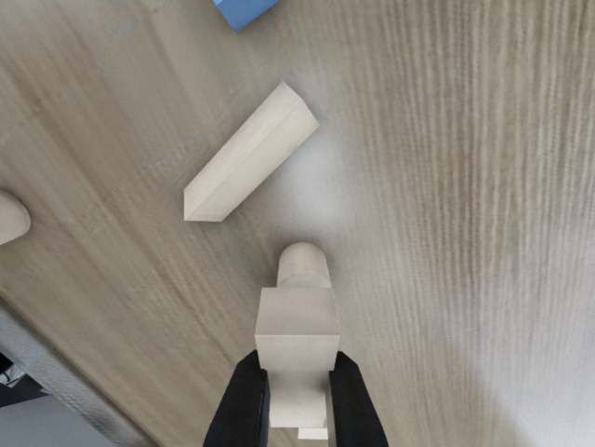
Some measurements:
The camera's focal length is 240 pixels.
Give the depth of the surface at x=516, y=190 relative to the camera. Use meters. About 0.134m from the camera.
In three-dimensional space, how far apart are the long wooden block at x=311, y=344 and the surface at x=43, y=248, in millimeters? About 172mm apart.
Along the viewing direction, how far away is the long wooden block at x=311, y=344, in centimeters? Close to 8.3cm.
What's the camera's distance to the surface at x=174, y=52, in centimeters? About 10.7cm from the camera.
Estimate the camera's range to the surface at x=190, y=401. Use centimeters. Approximately 20.8cm.
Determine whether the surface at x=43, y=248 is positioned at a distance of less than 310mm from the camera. Yes
